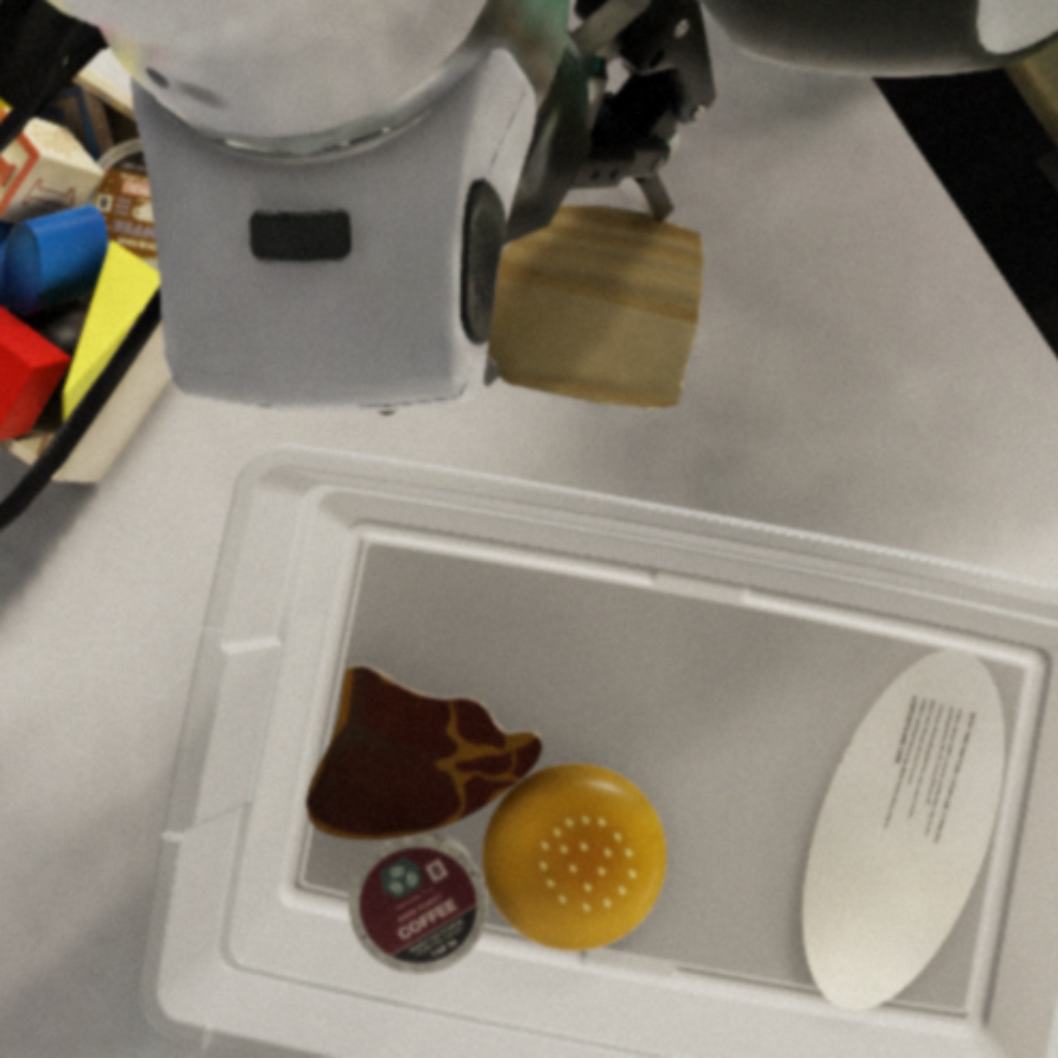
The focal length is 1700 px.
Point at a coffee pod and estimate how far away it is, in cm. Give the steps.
Pixel: (431, 913)
Edge pixels: (387, 843), (449, 966)
Size in the image = sqrt((449 - 387)^2 + (966 - 843)^2) = 138 px
Real size ≈ 5.0 cm
Depth = focal length * real size / size in the image = 1700 * 5.0 / 138 = 61.6 cm
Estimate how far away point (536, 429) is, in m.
0.673
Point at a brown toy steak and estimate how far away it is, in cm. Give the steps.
Pixel: (371, 761)
Edge pixels: (330, 743), (498, 796)
Size in the image = sqrt((498 - 330)^2 + (796 - 743)^2) = 176 px
Real size ≈ 6.8 cm
Depth = focal length * real size / size in the image = 1700 * 6.8 / 176 = 65.7 cm
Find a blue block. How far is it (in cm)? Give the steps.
Pixel: (67, 243)
Edge pixels: (2, 274), (108, 245)
Size in the image = sqrt((108 - 2)^2 + (274 - 245)^2) = 110 px
Real size ≈ 3.9 cm
Depth = focal length * real size / size in the image = 1700 * 3.9 / 110 = 60.3 cm
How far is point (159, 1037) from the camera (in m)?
0.666
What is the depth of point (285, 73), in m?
0.302
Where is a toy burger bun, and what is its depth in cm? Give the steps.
Pixel: (609, 870)
Edge pixels: (508, 922), (640, 791)
Size in the image = sqrt((640 - 508)^2 + (922 - 791)^2) = 186 px
Real size ≈ 7.1 cm
Depth = focal length * real size / size in the image = 1700 * 7.1 / 186 = 64.9 cm
